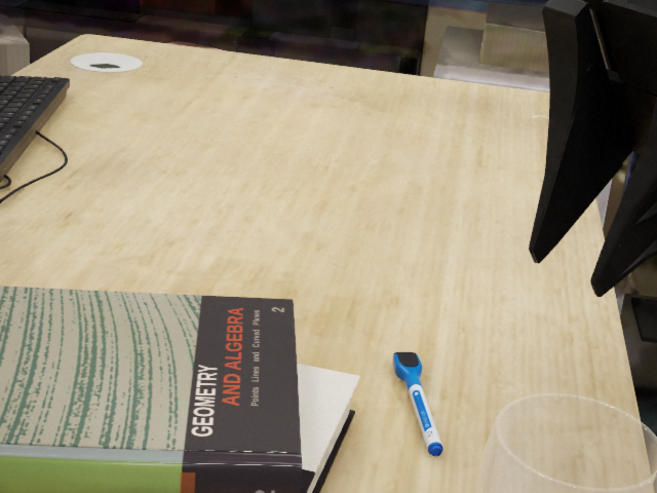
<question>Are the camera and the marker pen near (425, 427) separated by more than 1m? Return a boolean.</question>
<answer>false</answer>
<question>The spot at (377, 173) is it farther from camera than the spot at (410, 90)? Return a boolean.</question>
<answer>false</answer>
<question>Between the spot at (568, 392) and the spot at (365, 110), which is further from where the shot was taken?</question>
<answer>spot at (365, 110)</answer>
